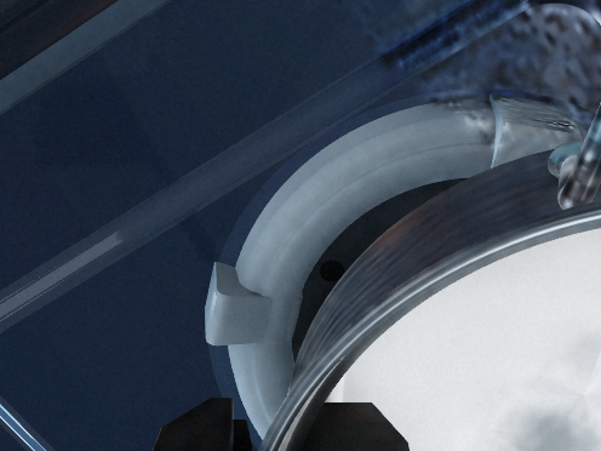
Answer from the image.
### Does the spot at pixel 244,450 appear deeper in the image than the spot at pixel 365,106? (Y/N)
N

### how far is the spot at pixel 581,389 from the spot at pixel 114,438 in real life
In cm, please. Round it.
8

### distance the spot at pixel 178,347 and the spot at pixel 244,450
In cm, please. Round it.
5

### Depth estimate for the spot at pixel 505,421, please. In cm, please. Round it.
17

### How far away from the viewer does the spot at pixel 114,438 sit (cm)? Round it.
20

### Estimate the distance that separates the spot at pixel 365,106 and the spot at pixel 505,421. In cm, please. Round it.
5

### Tell me the distance from the camera to the spot at pixel 361,125. In cm, please. Round it.
17

### Depth of the spot at pixel 581,389 from the viewer (cm)? Round it.
16

